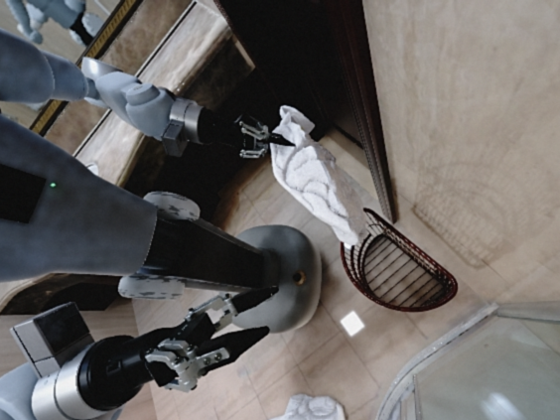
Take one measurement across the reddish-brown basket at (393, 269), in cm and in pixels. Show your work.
True size: about 23.3 cm
Edges: (370, 299), (415, 244)
Size in pixels = sqrt((415 - 370)^2 + (299 - 244)^2) = 71 px
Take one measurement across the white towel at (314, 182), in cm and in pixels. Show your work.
True size: about 31.7 cm
Edges: (279, 126), (354, 245)
Size in pixels = sqrt((354 - 279)^2 + (245 - 126)^2) = 141 px
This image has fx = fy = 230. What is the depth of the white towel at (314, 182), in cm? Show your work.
Depth = focal length * true size / size in pixels = 230 * 31.7 / 141 = 51.7 cm
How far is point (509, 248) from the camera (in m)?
0.495
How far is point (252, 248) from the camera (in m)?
0.988
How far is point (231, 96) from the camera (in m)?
1.144
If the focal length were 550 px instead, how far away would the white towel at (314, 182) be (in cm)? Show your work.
Depth = focal length * true size / size in pixels = 550 * 31.7 / 141 = 123.7 cm
